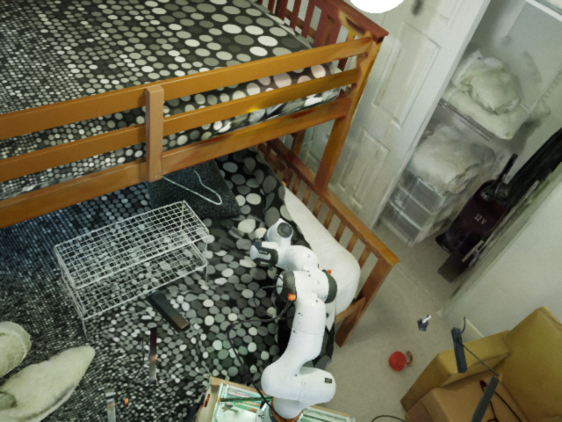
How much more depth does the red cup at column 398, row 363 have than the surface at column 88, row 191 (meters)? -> ~1.35 m
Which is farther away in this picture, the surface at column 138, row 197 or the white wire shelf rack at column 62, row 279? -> The surface at column 138, row 197
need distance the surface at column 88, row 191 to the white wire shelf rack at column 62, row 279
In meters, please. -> ~0.53 m
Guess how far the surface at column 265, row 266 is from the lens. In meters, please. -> ~2.37 m
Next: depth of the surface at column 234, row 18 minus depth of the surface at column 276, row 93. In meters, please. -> ~0.34 m
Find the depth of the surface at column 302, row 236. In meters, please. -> ~2.47 m
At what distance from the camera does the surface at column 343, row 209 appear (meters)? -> ~2.56 m
